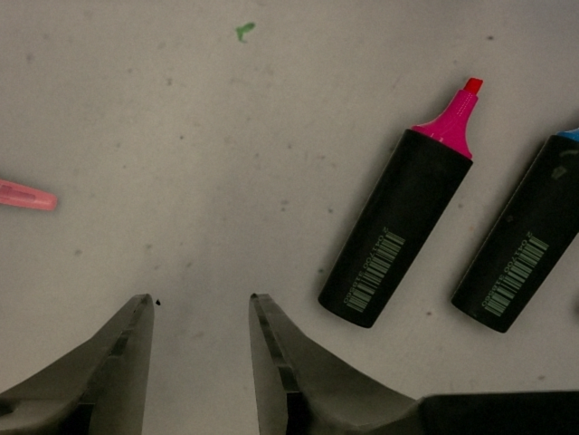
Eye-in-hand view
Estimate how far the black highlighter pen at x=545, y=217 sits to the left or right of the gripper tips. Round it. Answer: 0.12 m right
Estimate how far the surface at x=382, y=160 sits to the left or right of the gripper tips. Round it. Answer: 0.07 m right
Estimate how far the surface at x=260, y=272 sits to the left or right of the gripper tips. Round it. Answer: 0.02 m right
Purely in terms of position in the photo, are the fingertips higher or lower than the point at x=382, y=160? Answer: Lower
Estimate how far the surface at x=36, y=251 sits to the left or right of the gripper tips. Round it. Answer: 0.07 m left
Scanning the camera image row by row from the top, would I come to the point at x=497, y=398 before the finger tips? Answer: No
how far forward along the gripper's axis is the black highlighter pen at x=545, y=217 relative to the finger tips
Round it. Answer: About 0.04 m
